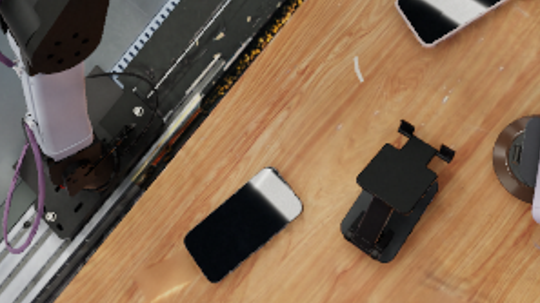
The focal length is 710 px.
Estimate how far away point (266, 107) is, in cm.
87.9
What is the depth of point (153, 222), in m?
0.89
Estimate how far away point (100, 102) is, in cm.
94.4
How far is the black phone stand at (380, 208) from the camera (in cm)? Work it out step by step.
True size ≈ 13.9 cm
Edge pixels: (356, 247), (424, 141)
Size in the image = sqrt((424 - 356)^2 + (247 - 141)^2) = 126 px
Distance = focal length * true size / size in the image = 710 * 13.9 / 126 = 78.3 cm
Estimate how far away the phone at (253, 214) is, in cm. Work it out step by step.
True size ≈ 14.7 cm
Edge pixels: (196, 263), (289, 185)
Size in the image = sqrt((289 - 196)^2 + (263 - 185)^2) = 121 px
Distance = focal length * true size / size in the image = 710 * 14.7 / 121 = 86.3 cm
